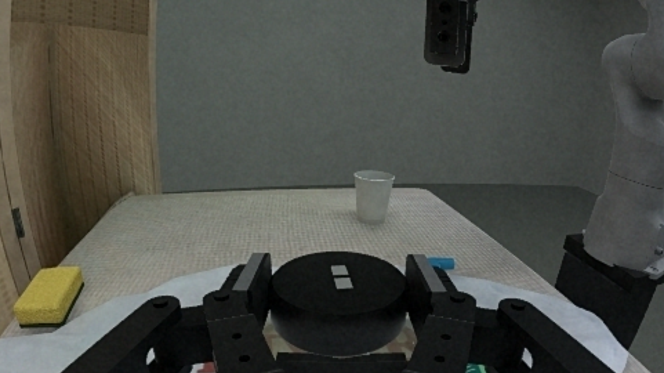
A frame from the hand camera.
<question>Please give the three-axis offset from the jaws to the yellow sponge.</question>
<answer>332 millimetres left, 108 millimetres down and 154 millimetres forward, gripper frame.</answer>
